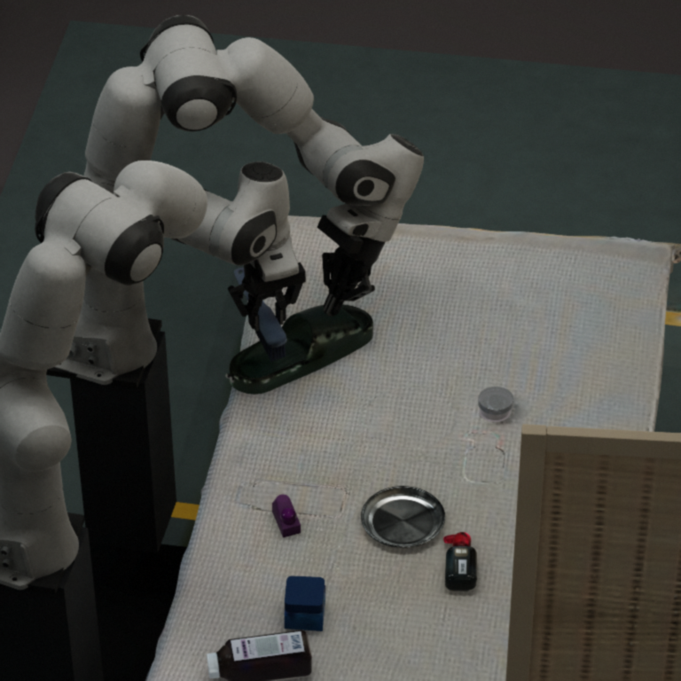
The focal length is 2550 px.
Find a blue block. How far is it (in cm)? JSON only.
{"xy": [305, 615], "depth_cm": 410.8}
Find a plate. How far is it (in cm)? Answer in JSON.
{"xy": [396, 517], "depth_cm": 431.3}
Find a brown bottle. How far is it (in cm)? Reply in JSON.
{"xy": [263, 650], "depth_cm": 402.7}
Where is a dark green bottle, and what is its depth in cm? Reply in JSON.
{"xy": [465, 568], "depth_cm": 418.4}
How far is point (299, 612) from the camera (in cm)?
410.8
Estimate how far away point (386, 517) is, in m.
4.313
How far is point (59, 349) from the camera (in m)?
3.924
